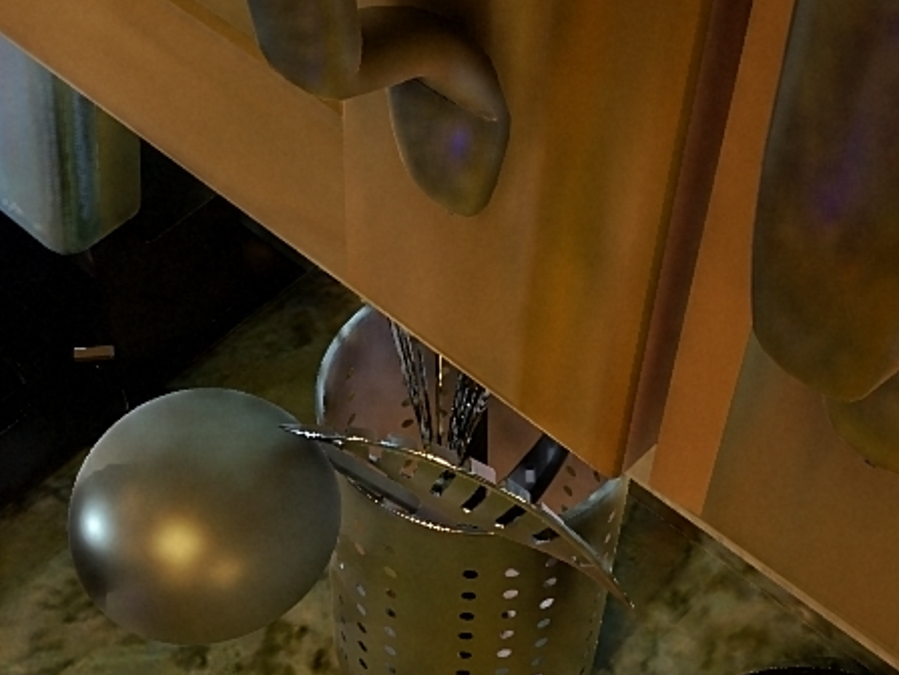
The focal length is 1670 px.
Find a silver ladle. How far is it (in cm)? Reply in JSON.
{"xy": [173, 547], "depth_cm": 51.1}
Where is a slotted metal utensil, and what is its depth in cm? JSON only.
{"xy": [482, 515], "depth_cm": 55.6}
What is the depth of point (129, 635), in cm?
76.2
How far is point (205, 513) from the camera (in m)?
0.512
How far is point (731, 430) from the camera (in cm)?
16.8
